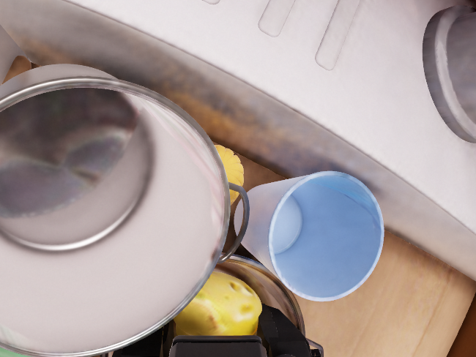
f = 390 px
Prompt: am I lined up on the tall metal pot @ (80, 222) to within 40 millimeters
Options: No | Yes
Response: No

Prompt: How much lateral travel brings the tool tip in line with the blue cup @ (307, 216)?
Options: 47 millimeters to the right | 47 millimeters to the left
Response: 47 millimeters to the right

Prompt: what's the forward distance to the tall metal pot @ (80, 222) from the fingertips along the approach axis
Measure in mm.
Response: 9 millimeters

Prompt: find the forward offset of the blue cup @ (307, 216) from the fingertips along the approach axis
Options: 14 millimeters | 28 millimeters
Response: 28 millimeters

